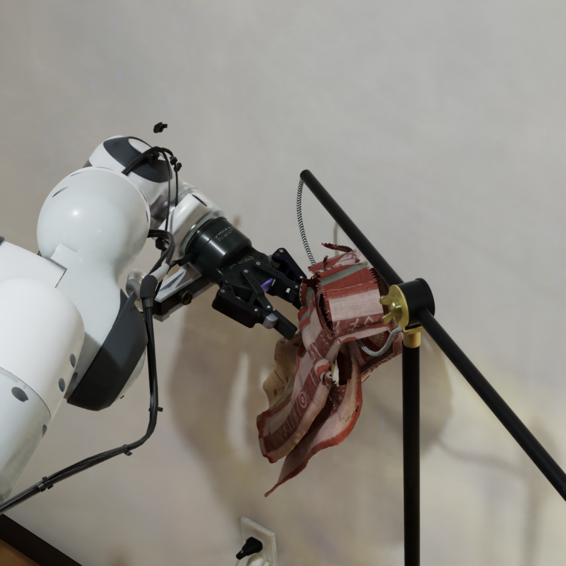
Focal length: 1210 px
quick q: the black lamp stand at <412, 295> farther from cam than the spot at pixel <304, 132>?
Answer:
No.
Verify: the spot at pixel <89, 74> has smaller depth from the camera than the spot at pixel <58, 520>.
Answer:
Yes.
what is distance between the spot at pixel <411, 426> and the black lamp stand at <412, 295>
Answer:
0.6 ft.
